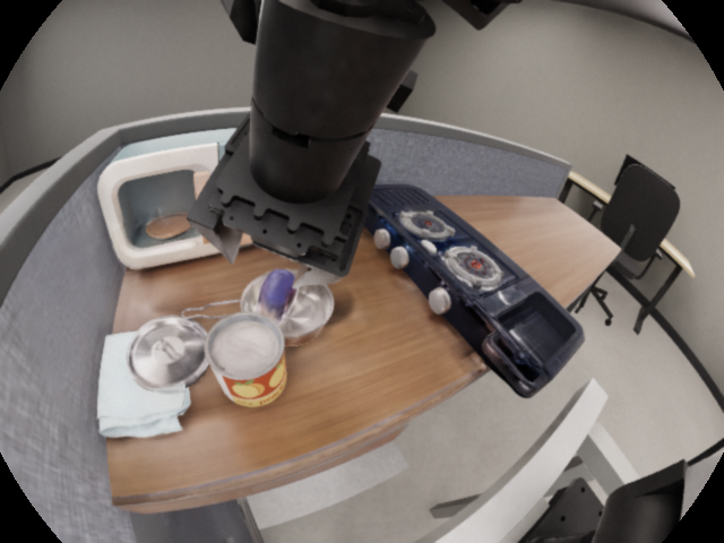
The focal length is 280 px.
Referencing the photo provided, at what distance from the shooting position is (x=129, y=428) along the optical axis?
152mm

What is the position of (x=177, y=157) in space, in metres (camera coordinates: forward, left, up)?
(0.242, 0.204, 0.125)

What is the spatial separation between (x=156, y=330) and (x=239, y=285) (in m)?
0.116

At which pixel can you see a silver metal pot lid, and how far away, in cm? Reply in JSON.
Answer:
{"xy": [171, 338], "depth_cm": 22.4}

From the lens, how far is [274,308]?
0.850ft

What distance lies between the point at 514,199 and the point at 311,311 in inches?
30.96

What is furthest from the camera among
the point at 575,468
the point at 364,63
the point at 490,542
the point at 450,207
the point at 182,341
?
the point at 450,207

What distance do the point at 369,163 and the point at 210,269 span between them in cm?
25.1

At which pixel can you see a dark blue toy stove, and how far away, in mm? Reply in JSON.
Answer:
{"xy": [422, 226], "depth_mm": 405}

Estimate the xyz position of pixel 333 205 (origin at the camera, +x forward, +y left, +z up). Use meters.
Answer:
(0.152, 0.016, 0.037)

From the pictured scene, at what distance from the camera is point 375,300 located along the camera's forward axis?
336 mm

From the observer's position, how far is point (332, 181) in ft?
0.436

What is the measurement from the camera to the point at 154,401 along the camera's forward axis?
0.177m

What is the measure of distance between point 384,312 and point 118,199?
0.352 meters

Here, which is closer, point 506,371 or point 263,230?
point 263,230

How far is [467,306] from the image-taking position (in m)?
0.296

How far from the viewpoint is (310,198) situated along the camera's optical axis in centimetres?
14.2

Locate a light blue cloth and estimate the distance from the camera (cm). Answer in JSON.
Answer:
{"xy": [138, 419], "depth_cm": 16.1}

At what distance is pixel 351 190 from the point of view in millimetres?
158

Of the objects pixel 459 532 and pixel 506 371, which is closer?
pixel 459 532
